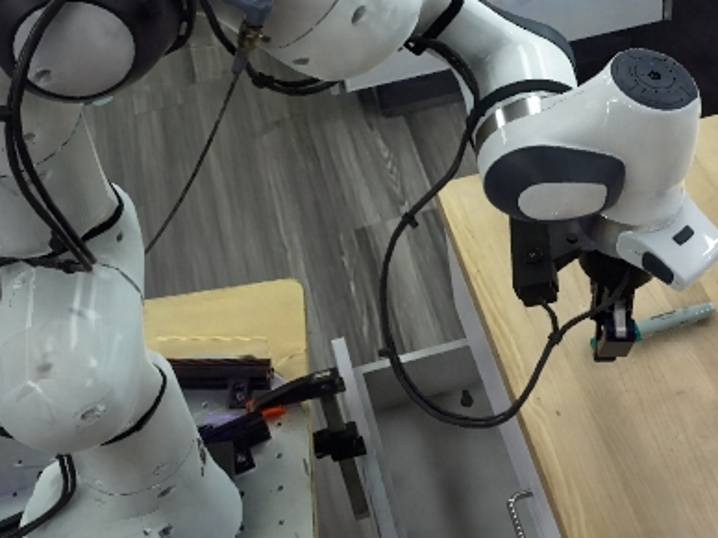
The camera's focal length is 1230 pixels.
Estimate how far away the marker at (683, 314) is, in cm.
133.9
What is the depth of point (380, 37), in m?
0.823
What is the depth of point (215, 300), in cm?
148.3
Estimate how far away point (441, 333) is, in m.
2.403
